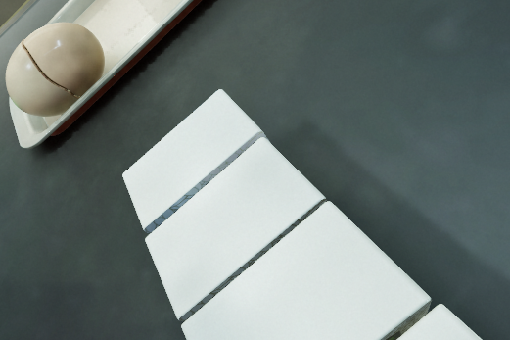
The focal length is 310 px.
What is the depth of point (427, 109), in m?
0.10
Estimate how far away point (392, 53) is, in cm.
10.9
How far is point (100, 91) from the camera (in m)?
0.19
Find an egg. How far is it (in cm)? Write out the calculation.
Position in the image: (61, 44)
Endpoints: (46, 75), (89, 31)
Size in pixels = sqrt((89 - 46)^2 + (75 - 31)^2) = 62 px
Actual size: about 3.5 cm
Distance from the camera = focal length * actual size / size in pixels = 310 * 3.5 / 62 = 17.5 cm
